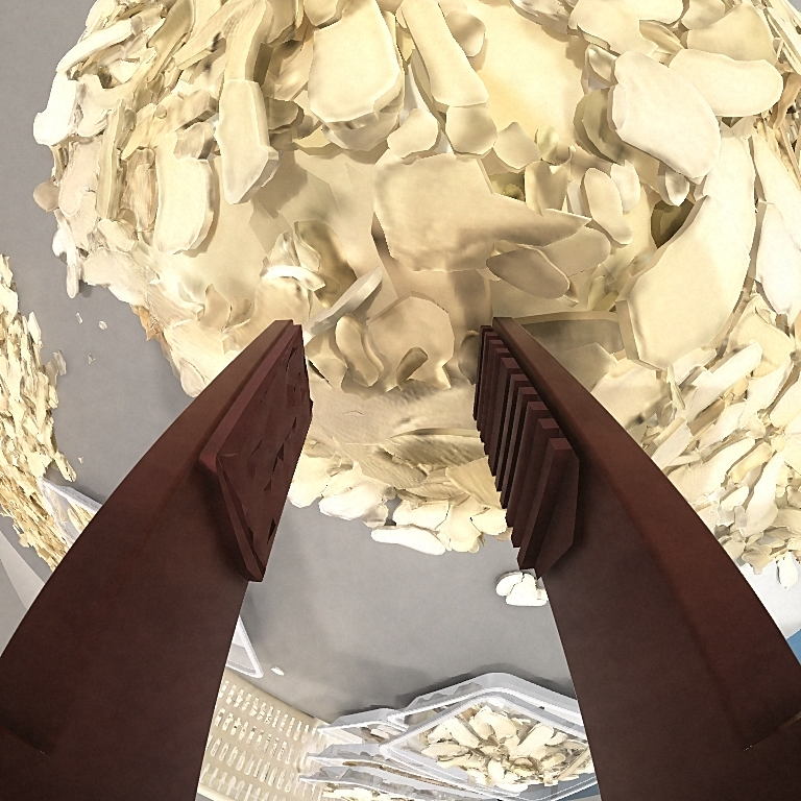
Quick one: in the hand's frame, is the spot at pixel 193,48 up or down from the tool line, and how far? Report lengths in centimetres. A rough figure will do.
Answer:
up: 9 cm
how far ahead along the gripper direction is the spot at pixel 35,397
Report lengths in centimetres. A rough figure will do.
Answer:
16 cm
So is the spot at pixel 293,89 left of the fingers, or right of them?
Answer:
left
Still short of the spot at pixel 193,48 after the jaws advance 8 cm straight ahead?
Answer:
nope
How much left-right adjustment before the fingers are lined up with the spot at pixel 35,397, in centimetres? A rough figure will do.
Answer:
left: 34 cm
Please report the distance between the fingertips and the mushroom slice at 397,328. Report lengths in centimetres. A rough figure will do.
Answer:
1 cm
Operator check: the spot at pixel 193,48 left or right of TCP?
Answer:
left
